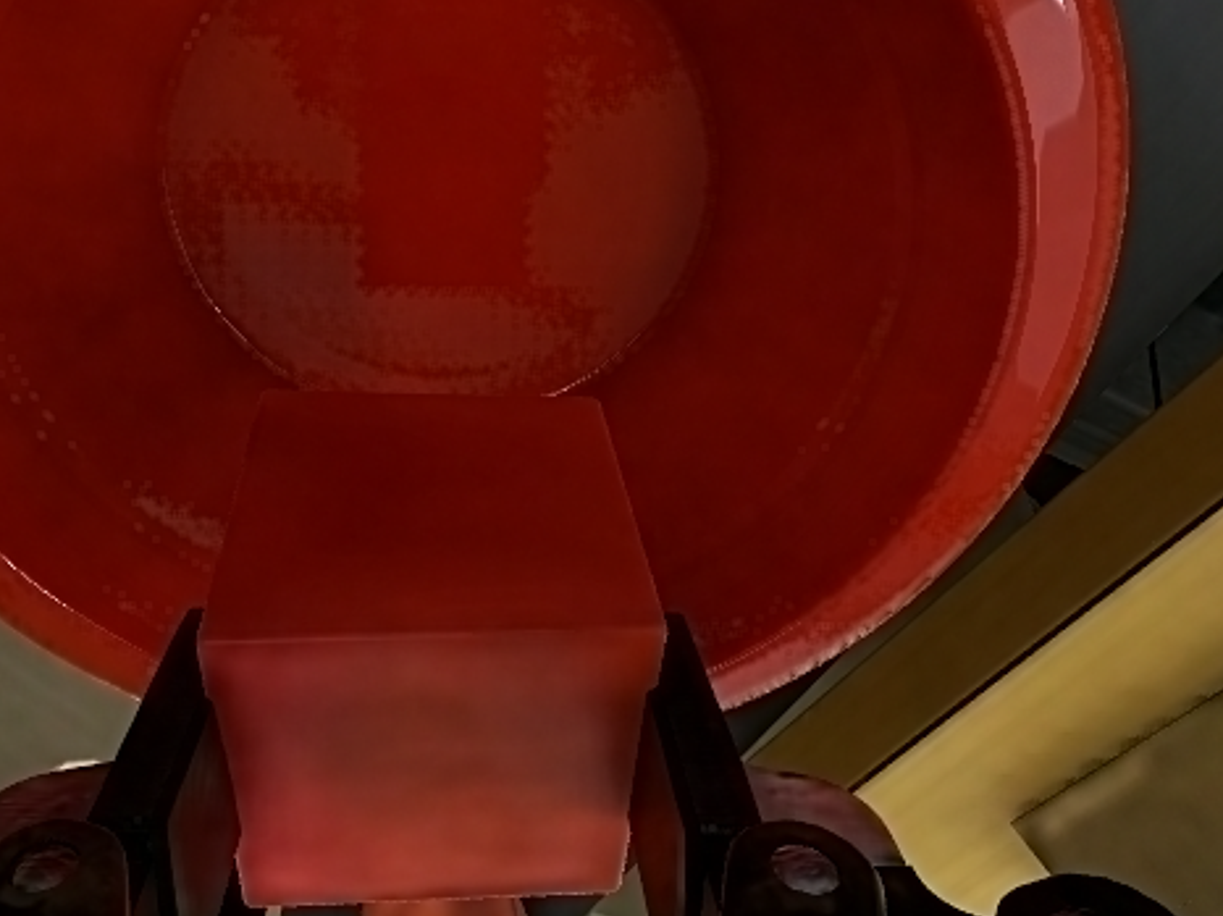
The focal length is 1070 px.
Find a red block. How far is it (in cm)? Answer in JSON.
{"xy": [371, 615], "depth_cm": 10.4}
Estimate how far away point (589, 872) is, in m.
0.127
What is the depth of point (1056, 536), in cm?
21.2
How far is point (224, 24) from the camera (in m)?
0.167
